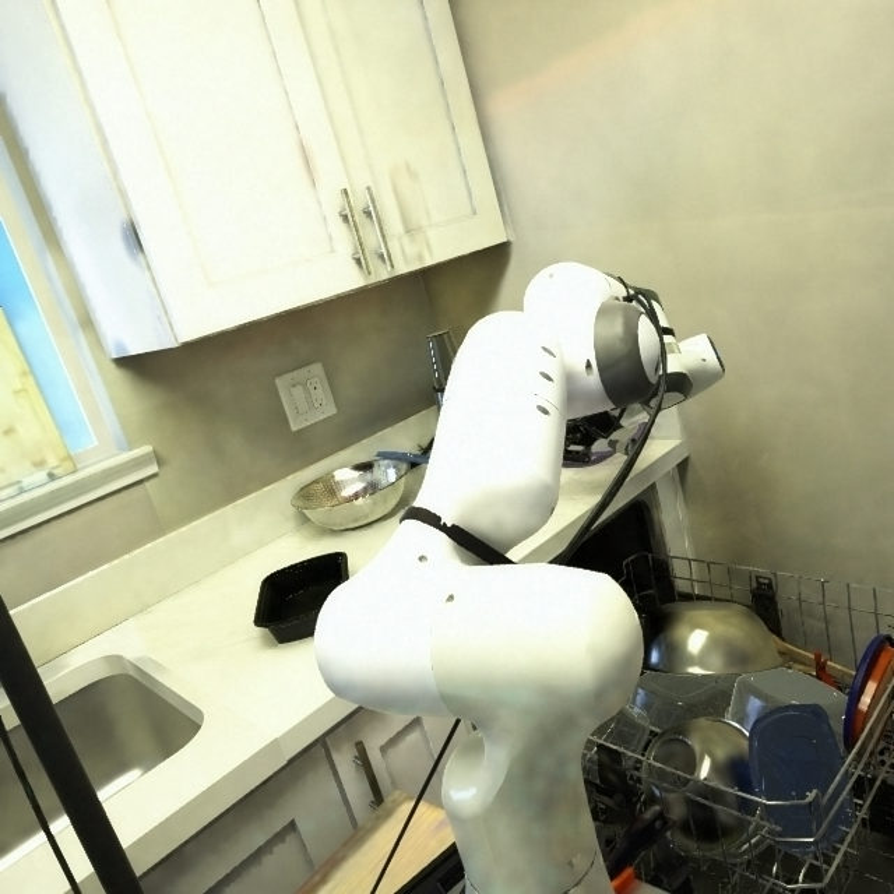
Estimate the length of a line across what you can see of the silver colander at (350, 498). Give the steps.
Physical size ≈ 21.0 cm
Edge pixels: (306, 513), (404, 480)
Size in the image = √((404 − 306)² + (513 − 480)²) = 103 px
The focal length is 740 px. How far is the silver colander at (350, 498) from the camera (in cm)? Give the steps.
Depth = focal length × physical size ÷ size in the image = 740 × 21.0 ÷ 103 = 150.9 cm
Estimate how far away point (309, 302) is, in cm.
128.5
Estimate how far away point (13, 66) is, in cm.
117.9
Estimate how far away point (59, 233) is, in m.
1.320
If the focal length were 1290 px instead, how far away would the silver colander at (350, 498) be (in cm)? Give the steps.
Depth = focal length × physical size ÷ size in the image = 1290 × 21.0 ÷ 103 = 263.0 cm
